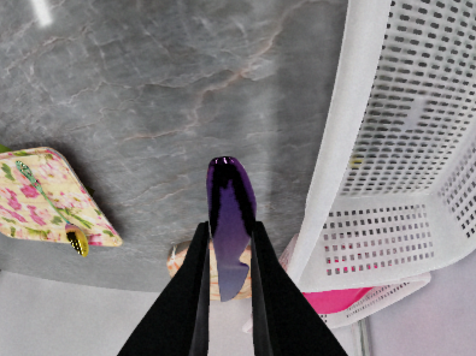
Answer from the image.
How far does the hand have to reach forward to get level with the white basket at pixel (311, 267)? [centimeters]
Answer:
10.6 centimeters ahead.
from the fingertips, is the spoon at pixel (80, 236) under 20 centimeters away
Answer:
No
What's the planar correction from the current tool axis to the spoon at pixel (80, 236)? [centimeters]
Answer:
Aligning the claw with the spoon at pixel (80, 236) in the gripper's frame takes 24.7 centimeters to the left and 17.6 centimeters down.
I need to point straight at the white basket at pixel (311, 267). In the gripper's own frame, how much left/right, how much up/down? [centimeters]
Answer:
Go 9.0 centimeters to the right and 13.4 centimeters down.
